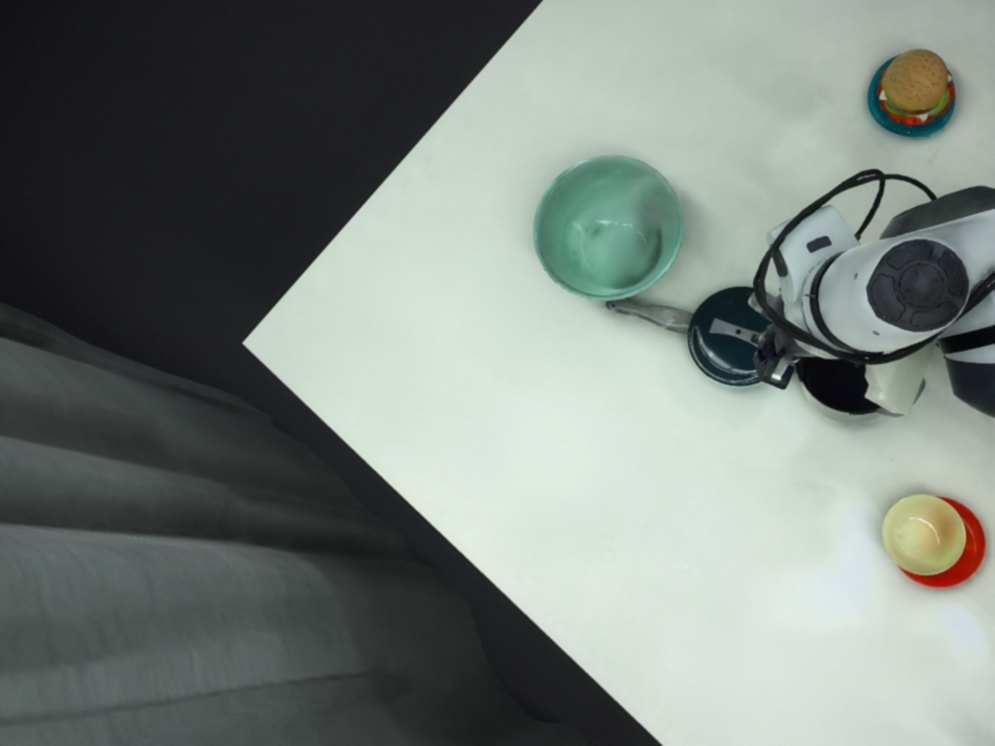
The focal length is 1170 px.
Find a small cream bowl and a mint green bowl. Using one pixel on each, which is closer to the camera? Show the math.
Small cream bowl: pixel (931, 550), depth ≈ 122.3 cm
Mint green bowl: pixel (596, 243), depth ≈ 138.0 cm
Compare the depths: 122.3 < 138.0
Answer: small cream bowl
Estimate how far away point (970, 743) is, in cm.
119.0
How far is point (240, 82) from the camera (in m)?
2.438
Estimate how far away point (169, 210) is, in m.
2.420
